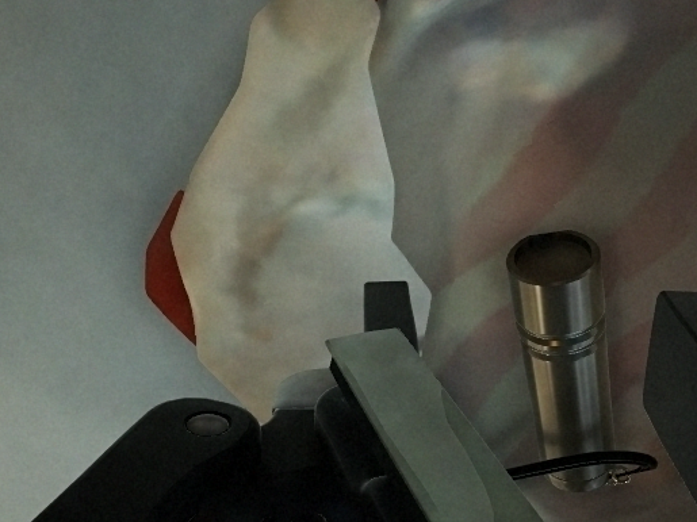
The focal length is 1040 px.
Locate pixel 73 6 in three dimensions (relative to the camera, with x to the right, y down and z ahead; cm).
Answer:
(-7.3, -6.7, 27.5)

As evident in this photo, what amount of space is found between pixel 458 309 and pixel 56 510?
9.08 inches

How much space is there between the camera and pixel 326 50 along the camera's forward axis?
0.217 meters

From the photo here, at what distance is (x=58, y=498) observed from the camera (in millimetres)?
103

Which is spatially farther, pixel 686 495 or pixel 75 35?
pixel 686 495

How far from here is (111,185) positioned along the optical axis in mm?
308

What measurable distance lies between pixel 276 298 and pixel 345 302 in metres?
0.021

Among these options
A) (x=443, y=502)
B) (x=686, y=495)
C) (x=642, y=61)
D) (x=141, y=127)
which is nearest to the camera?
(x=443, y=502)

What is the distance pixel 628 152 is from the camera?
287mm

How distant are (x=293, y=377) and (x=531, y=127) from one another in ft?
0.537

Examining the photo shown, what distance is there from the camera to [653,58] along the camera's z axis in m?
0.270

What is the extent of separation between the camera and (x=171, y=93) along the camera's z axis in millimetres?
289

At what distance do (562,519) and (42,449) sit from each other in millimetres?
187

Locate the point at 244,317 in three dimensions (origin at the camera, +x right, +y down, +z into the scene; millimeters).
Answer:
(-28, 15, 284)

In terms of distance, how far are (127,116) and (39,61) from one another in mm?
28

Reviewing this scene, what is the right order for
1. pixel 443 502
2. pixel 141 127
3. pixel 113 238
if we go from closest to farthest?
pixel 443 502 < pixel 141 127 < pixel 113 238

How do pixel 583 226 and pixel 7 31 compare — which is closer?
pixel 7 31

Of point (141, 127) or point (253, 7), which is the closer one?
point (253, 7)

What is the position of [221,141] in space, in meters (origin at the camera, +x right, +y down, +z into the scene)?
(-0.029, -0.027, 0.238)

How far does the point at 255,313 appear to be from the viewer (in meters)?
0.282

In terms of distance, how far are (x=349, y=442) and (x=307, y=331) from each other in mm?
183

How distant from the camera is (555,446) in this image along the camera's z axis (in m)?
0.326

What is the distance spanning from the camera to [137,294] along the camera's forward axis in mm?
331
